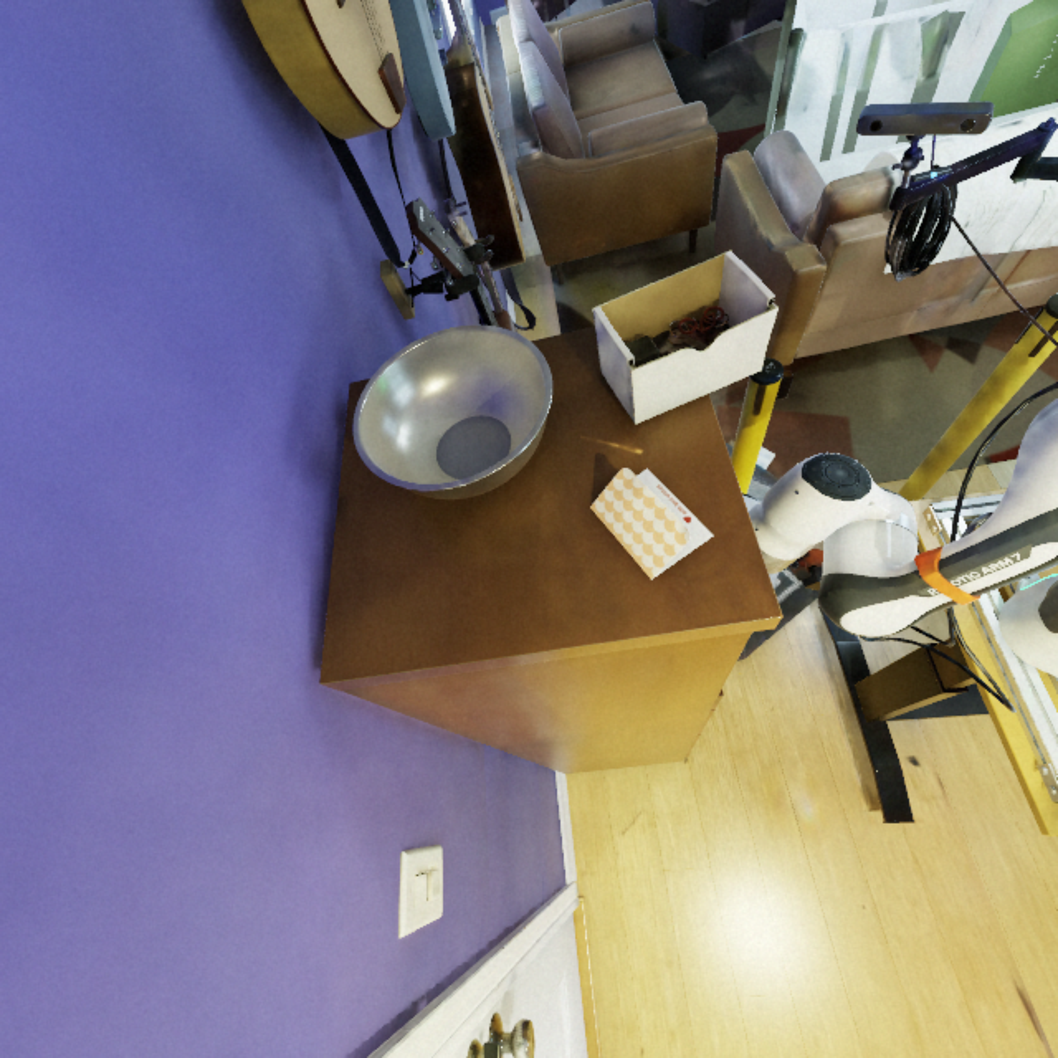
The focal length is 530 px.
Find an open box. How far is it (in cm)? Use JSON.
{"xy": [743, 298], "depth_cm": 50.4}
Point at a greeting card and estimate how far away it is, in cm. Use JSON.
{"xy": [647, 529], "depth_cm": 46.4}
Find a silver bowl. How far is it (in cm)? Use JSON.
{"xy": [452, 420], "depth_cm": 58.8}
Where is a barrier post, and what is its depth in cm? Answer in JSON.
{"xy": [1022, 369], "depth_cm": 112.3}
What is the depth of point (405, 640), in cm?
48.2
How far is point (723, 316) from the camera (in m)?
0.533
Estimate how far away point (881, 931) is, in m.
1.429
